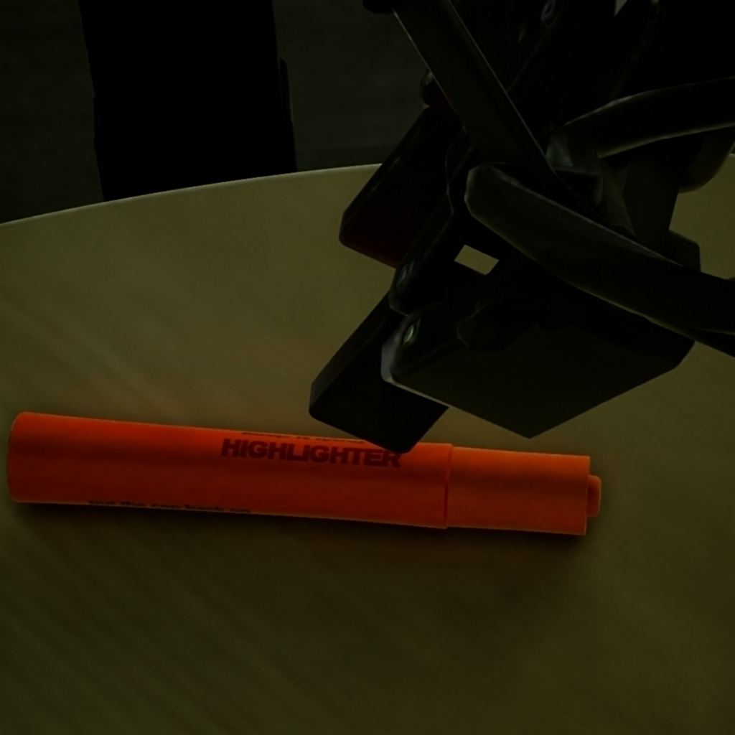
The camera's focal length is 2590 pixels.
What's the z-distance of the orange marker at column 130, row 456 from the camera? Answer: About 51.5 cm
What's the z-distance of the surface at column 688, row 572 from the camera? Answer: About 51.0 cm
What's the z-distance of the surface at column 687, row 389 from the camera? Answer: About 54.2 cm
